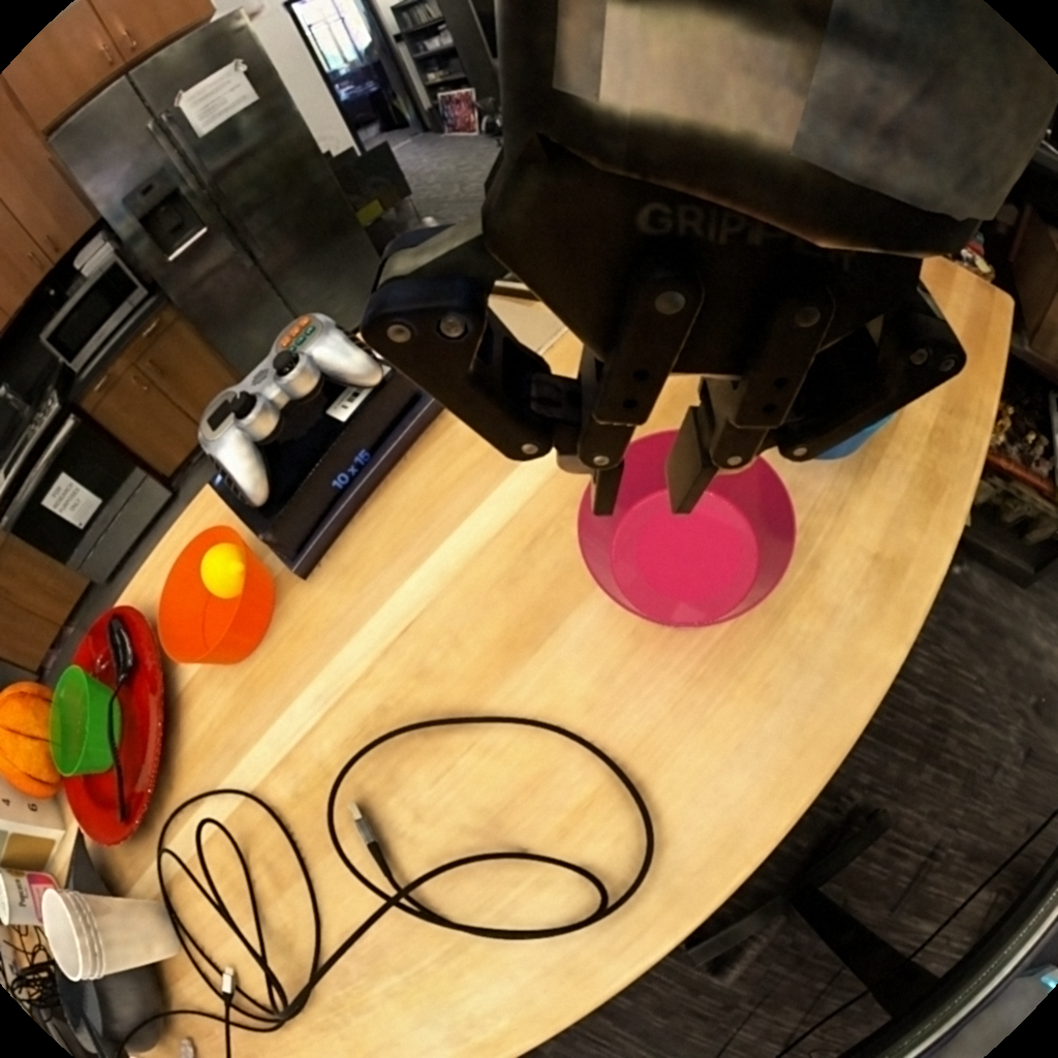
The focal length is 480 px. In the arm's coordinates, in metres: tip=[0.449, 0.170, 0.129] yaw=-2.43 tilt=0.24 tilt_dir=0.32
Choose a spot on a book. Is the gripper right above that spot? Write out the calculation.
Book: at (343, 506)
Where the gripper would land: (650, 602)
Offset right in the picture ~ -0.221 m
Offset up in the picture ~ 0.090 m
Picture right, in the arm's axes = (cos(yaw), sin(yaw)) = (cos(-2.43), sin(-2.43)) = (-0.757, -0.653)
Picture up, in the arm's axes = (-sin(yaw), cos(yaw)) = (0.653, -0.757)
Move = offset right * picture right + offset up * picture up = -0.221 * (-0.757, -0.653) + 0.090 * (0.653, -0.757) = (0.226, 0.076) m
New position = tip + move = (0.449, 0.170) + (0.226, 0.076) = (0.675, 0.246) m
Length of the move = sqrt(0.226**2 + 0.076**2) = 0.238 m
Lined up (within 0.02 m)? 0.238 >= 0.02, so no
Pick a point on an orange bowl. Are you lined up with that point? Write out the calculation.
Orange bowl: at (192, 609)
Where the gripper would land: (650, 602)
Offset right in the picture ~ -0.387 m
Offset up in the picture ~ 0.010 m
Picture right, in the arm's axes = (cos(yaw), sin(yaw)) = (cos(-2.43), sin(-2.43)) = (-0.757, -0.653)
Picture up, in the arm's axes = (-sin(yaw), cos(yaw)) = (0.653, -0.757)
Move = offset right * picture right + offset up * picture up = -0.387 * (-0.757, -0.653) + 0.010 * (0.653, -0.757) = (0.299, 0.245) m
New position = tip + move = (0.449, 0.170) + (0.299, 0.245) = (0.748, 0.415) m
Length of the move = sqrt(0.299**2 + 0.245**2) = 0.387 m
Lined up (within 0.02 m)? 0.387 >= 0.02, so no
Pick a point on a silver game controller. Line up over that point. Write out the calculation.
Silver game controller: at (232, 428)
Where the gripper would land: (650, 602)
Offset right in the picture ~ -0.270 m
Offset up in the picture ~ 0.113 m
Picture right, in the arm's axes = (cos(yaw), sin(yaw)) = (cos(-2.43), sin(-2.43)) = (-0.757, -0.653)
Picture up, in the arm's axes = (-sin(yaw), cos(yaw)) = (0.653, -0.757)
Move = offset right * picture right + offset up * picture up = -0.270 * (-0.757, -0.653) + 0.113 * (0.653, -0.757) = (0.278, 0.091) m
New position = tip + move = (0.449, 0.170) + (0.278, 0.091) = (0.727, 0.261) m
Length of the move = sqrt(0.278**2 + 0.091**2) = 0.293 m
Lined up before moving (within 0.02 m)? 0.293 >= 0.02, so no
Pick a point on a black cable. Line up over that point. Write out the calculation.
Black cable: at (384, 868)
Where the gripper would land: (650, 602)
Offset right in the picture ~ -0.161 m
Offset up in the picture ~ -0.164 m
Picture right, in the arm's axes = (cos(yaw), sin(yaw)) = (cos(-2.43), sin(-2.43)) = (-0.757, -0.653)
Picture up, in the arm's axes = (-sin(yaw), cos(yaw)) = (0.653, -0.757)
Move = offset right * picture right + offset up * picture up = -0.161 * (-0.757, -0.653) + (-0.164) * (0.653, -0.757) = (0.015, 0.229) m
New position = tip + move = (0.449, 0.170) + (0.015, 0.229) = (0.464, 0.399) m
Length of the move = sqrt(0.015**2 + 0.229**2) = 0.229 m
Lined up before moving (within 0.02 m)? 0.229 >= 0.02, so no
